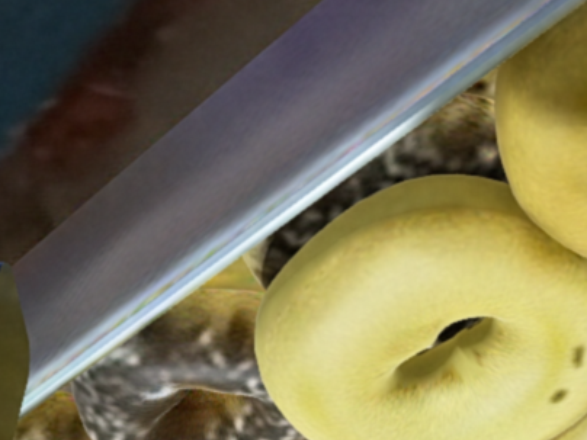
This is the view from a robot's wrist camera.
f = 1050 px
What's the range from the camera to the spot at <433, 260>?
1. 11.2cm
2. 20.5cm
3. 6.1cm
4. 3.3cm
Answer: 2
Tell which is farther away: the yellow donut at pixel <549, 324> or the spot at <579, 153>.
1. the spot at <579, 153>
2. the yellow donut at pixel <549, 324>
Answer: 2
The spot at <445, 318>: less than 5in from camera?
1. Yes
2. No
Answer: 2
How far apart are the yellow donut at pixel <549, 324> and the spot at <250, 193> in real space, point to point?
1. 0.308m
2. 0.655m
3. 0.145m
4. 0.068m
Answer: 4
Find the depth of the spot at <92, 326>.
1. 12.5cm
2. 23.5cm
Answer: 2
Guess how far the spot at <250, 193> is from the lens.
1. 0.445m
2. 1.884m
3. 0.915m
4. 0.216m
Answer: 4
